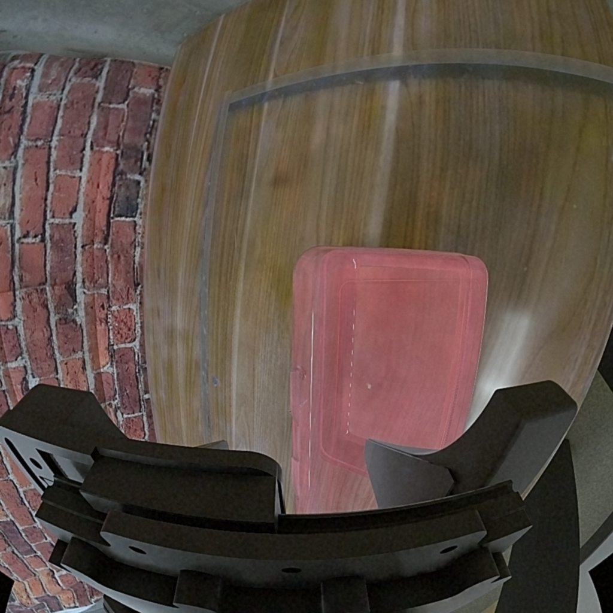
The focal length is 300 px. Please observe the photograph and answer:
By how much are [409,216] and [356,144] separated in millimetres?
89

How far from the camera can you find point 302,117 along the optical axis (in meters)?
0.290

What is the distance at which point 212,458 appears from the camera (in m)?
0.037

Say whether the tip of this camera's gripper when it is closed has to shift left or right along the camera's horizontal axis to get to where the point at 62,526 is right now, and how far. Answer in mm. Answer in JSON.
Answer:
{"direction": "left", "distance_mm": 32}

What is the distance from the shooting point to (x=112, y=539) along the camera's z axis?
25 mm

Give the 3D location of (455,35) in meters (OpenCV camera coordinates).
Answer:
(0.136, -0.246, 0.172)

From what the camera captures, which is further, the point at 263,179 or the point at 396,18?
the point at 263,179

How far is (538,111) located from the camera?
152mm

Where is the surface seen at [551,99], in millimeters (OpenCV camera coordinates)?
(192, -162, 142)

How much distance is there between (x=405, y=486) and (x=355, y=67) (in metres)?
0.343

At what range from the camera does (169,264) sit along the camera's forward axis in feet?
1.663

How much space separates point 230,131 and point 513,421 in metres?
0.441

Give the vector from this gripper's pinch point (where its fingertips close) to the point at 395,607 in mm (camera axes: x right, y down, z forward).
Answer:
(18, -33, -124)

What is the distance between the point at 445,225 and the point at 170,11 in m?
0.604

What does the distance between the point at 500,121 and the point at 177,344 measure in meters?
0.572

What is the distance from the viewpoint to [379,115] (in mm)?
238

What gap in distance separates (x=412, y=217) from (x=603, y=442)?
1.241 metres

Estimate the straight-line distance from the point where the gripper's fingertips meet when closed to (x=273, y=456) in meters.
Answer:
0.288

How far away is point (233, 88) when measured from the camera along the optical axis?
352 mm

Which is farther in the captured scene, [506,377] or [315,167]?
[315,167]

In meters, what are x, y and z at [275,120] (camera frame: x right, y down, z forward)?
(-0.037, -0.222, 0.314)

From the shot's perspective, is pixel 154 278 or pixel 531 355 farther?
pixel 154 278

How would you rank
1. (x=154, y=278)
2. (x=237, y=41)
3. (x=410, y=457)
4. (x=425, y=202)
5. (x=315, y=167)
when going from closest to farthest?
(x=410, y=457)
(x=425, y=202)
(x=315, y=167)
(x=237, y=41)
(x=154, y=278)

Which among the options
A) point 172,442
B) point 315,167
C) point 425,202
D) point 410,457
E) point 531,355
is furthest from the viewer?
point 172,442

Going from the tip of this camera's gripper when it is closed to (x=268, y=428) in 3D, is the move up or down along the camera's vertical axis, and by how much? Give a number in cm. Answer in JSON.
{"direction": "down", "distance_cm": 9.4}

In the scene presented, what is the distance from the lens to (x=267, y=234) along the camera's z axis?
0.345 m

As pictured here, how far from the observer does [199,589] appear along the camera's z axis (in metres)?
0.025
